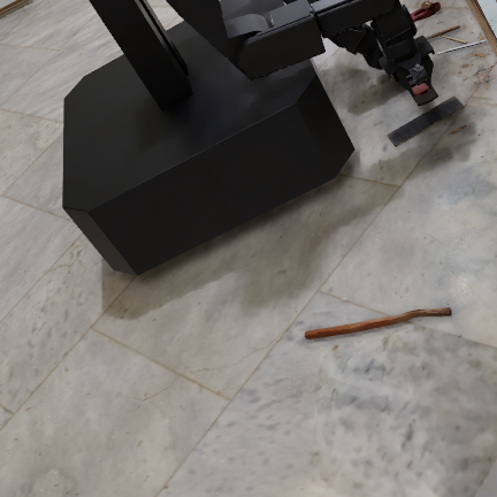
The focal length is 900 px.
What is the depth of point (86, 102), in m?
2.229
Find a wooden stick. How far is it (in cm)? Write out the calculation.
Pixel: (423, 313)
Endpoints: (305, 335), (452, 309)
Apparent size = √((452 - 305)² + (335 - 309)²) = 149 px
Actual size ≈ 27.1 cm
Depth = focal length · actual size / apparent size = 900 · 27.1 / 149 = 163.7 cm
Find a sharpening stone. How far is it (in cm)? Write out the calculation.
Pixel: (442, 111)
Endpoints: (391, 141), (460, 101)
Apparent size = √((460 - 391)² + (141 - 101)²) = 80 px
Actual size ≈ 16.6 cm
Depth = focal length · actual size / apparent size = 900 · 16.6 / 80 = 186.8 cm
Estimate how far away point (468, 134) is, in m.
1.851
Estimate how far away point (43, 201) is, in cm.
252.0
